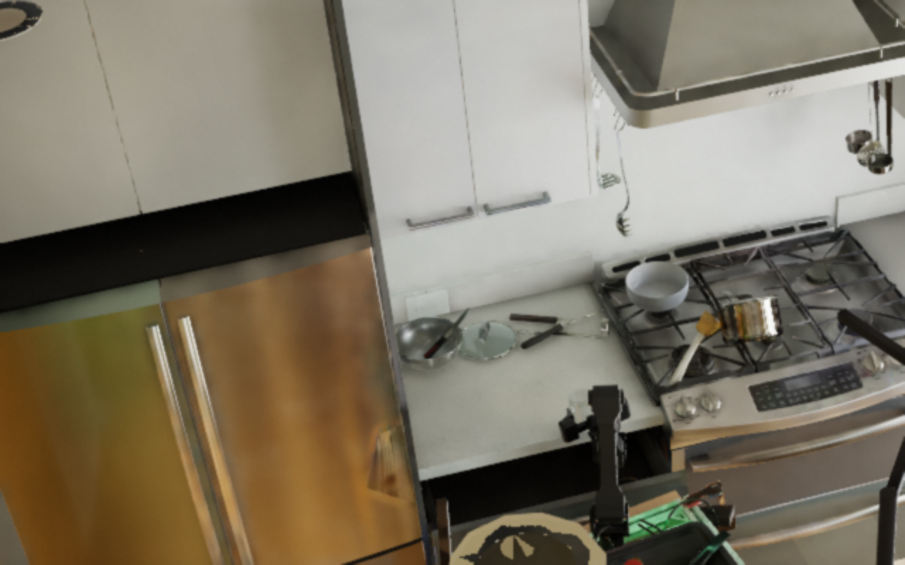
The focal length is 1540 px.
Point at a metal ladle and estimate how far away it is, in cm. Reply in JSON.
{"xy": [880, 161], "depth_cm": 416.1}
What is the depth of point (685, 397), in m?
3.989
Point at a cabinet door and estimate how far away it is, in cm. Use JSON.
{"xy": [514, 52], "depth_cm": 370.6}
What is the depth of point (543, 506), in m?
3.858
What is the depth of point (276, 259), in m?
3.292
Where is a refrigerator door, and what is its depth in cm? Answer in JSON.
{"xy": [279, 410], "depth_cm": 343.7}
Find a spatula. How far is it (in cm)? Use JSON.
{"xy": [710, 325], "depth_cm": 420.7}
